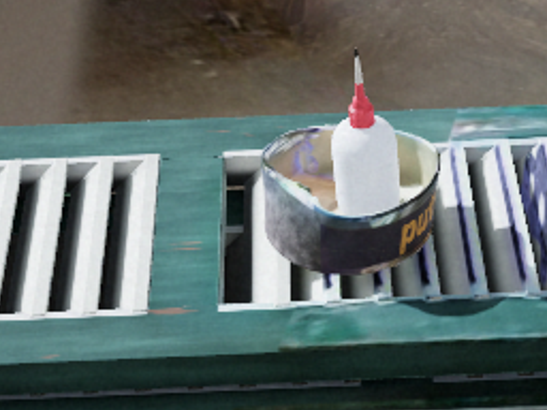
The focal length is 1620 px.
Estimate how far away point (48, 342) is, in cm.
133.4
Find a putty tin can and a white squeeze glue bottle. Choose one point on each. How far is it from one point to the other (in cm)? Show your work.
Putty tin can: at (310, 210), depth: about 135.8 cm
White squeeze glue bottle: at (357, 154), depth: about 135.5 cm
Difference in the image plane: about 6.1 cm
Depth difference = 135.8 - 135.5 = 0.3 cm
Distance = sqrt(difference in the image plane^2 + depth difference^2) = sqrt(6.1^2 + 0.3^2) = 6.1 cm
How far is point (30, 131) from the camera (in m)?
1.538
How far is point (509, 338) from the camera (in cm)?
132.9
